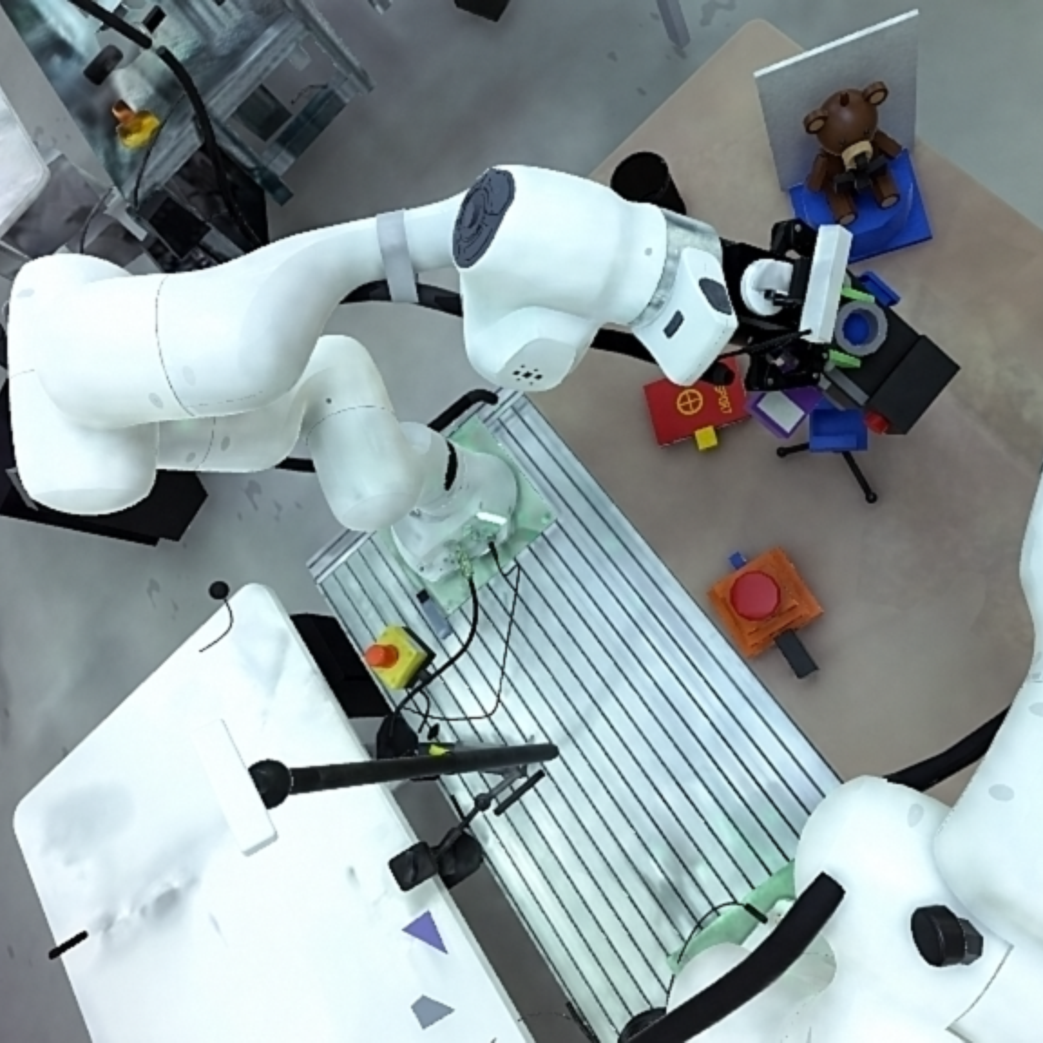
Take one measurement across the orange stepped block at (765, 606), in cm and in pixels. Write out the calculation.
True size ≈ 16.8 cm
Edges: (733, 556), (811, 675)
Apparent size = √((811 - 733)² + (675 - 556)²) = 142 px
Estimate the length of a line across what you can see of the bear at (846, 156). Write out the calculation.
True size ≈ 9.9 cm
Edges: (813, 164), (899, 144)
Apparent size = √((899 - 813)² + (164 - 144)²) = 88 px
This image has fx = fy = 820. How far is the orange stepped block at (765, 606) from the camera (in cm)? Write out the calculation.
Depth = focal length × true size / apparent size = 820 × 16.8 / 142 = 97.0 cm
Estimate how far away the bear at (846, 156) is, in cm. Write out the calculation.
Depth = focal length × true size / apparent size = 820 × 9.9 / 88 = 92.2 cm
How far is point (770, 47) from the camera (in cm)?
115.0
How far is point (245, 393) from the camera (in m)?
0.619
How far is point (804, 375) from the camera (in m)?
0.679
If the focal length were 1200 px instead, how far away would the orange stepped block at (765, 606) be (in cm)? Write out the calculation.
Depth = focal length × true size / apparent size = 1200 × 16.8 / 142 = 142.0 cm
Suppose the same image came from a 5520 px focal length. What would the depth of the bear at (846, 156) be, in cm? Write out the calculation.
Depth = focal length × true size / apparent size = 5520 × 9.9 / 88 = 621.0 cm
